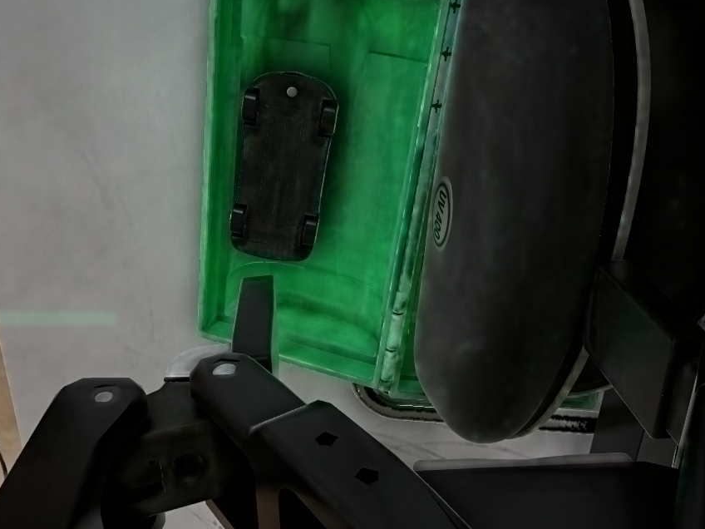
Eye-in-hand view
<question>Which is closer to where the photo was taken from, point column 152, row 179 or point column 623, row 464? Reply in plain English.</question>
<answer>Depth-wise, of point column 152, row 179 and point column 623, row 464, the nearer is point column 623, row 464.</answer>
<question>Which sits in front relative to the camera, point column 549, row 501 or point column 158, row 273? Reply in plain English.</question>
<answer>From the camera's viewpoint, the closer of point column 549, row 501 and point column 158, row 273 is point column 549, row 501.</answer>
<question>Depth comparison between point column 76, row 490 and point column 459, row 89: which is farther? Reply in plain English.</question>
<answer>Of point column 76, row 490 and point column 459, row 89, the one with the larger depth is point column 459, row 89.</answer>
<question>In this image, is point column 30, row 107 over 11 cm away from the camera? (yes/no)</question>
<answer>yes</answer>
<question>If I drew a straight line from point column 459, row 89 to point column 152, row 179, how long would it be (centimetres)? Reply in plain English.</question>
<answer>Measured point to point, point column 459, row 89 and point column 152, row 179 are 14.7 cm apart.</answer>
